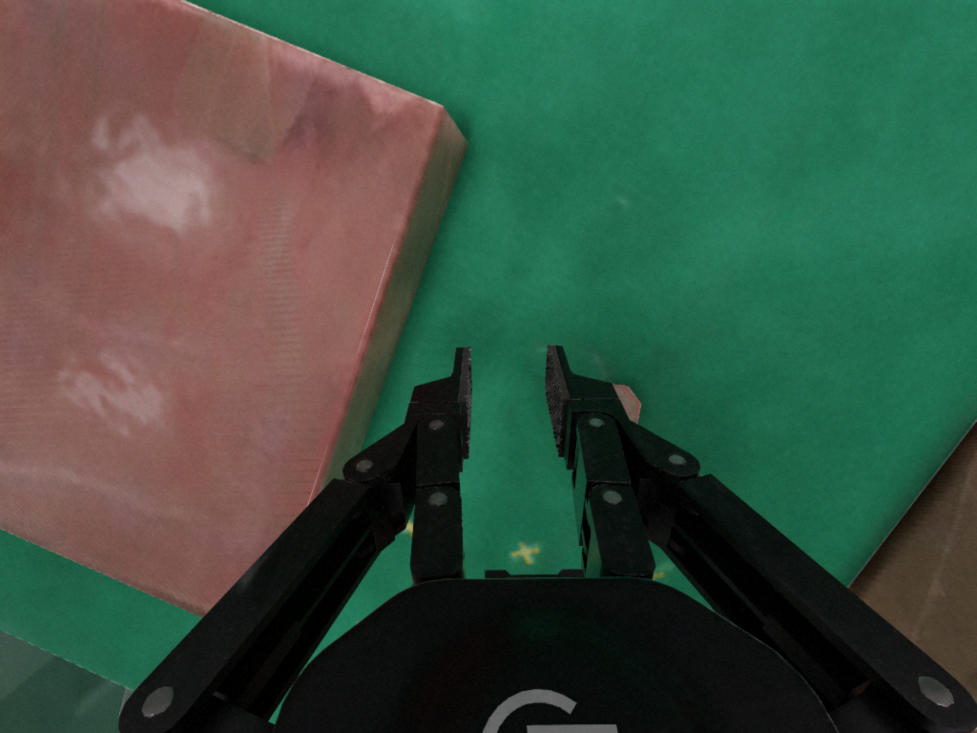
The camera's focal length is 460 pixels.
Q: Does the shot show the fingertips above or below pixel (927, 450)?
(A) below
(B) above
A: B
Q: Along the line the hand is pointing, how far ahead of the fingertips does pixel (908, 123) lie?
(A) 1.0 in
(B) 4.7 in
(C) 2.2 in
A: C
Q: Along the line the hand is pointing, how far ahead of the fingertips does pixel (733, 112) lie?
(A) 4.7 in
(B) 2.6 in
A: B
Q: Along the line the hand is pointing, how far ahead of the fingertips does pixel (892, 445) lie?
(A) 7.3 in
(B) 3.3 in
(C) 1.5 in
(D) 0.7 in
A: D
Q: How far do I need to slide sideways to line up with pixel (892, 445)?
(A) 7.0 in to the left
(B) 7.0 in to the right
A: B
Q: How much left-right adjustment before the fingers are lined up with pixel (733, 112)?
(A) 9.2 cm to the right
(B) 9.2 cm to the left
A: A
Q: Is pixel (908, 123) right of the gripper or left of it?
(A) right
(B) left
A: A
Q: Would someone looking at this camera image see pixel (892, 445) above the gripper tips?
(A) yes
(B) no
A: B
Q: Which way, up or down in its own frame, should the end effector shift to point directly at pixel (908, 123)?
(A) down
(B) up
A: B
